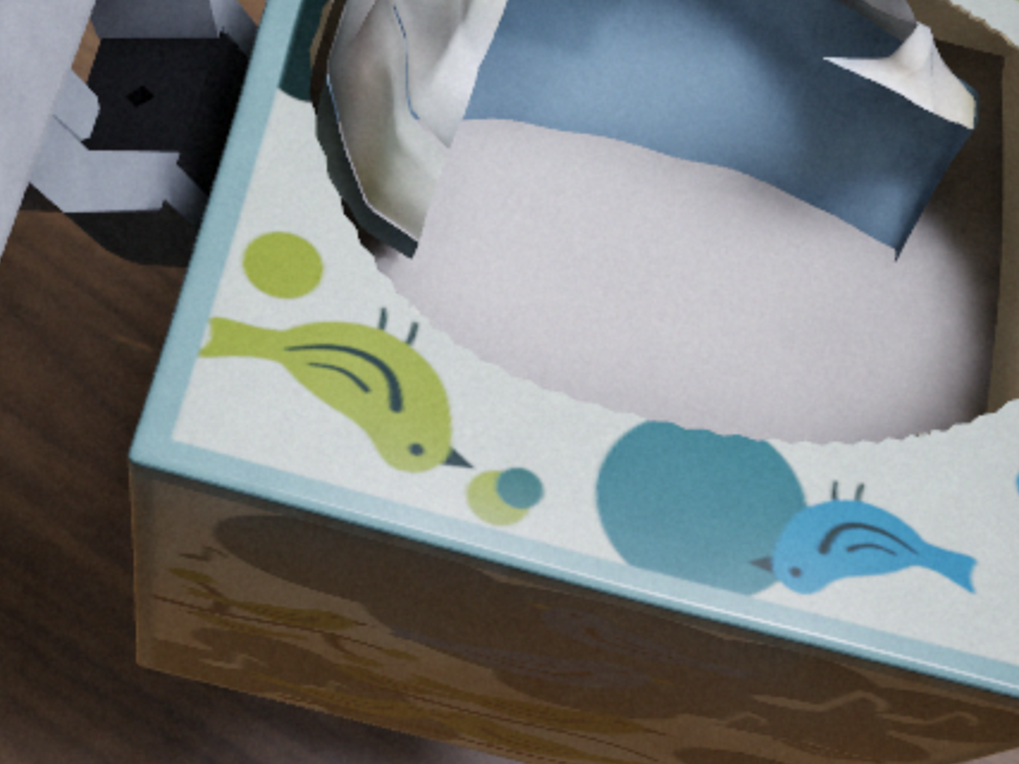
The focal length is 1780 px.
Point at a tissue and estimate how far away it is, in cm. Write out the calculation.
Pixel: (819, 70)
Endpoints: (334, 39), (932, 42)
Size in the image = sqrt((932 - 334)^2 + (42 - 39)^2) = 598 px
Real size: about 7.2 cm
Depth = focal length * real size / size in the image = 1780 * 7.2 / 598 = 21.4 cm
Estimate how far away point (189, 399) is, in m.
0.19
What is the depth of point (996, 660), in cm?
19.4
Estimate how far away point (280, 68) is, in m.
0.20
